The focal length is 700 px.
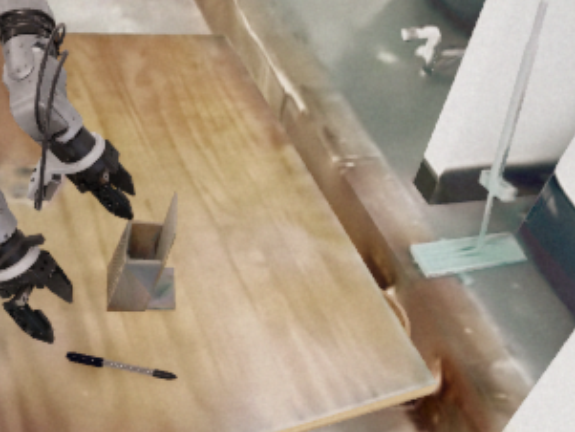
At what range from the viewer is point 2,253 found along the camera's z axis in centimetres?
81.5

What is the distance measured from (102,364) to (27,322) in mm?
142

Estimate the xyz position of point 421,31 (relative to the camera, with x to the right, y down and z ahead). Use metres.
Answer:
(0.482, -0.661, 2.483)

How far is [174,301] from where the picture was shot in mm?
1053

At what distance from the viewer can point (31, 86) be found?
867mm

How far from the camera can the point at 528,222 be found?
1942 mm

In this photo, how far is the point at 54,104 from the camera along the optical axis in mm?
869

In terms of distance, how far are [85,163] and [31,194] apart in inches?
3.52

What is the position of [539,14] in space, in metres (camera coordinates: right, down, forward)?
(0.593, -0.475, 1.594)

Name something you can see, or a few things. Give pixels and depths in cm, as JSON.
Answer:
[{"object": "pen", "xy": [142, 369], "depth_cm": 95.5}, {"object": "teal flat mop", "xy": [509, 247], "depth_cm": 199.2}, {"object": "open grey box", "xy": [134, 291], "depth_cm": 100.9}]

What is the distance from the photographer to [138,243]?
1.054 meters

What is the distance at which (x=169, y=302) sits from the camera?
104.9 cm

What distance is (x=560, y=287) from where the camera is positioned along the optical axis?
5.998 ft
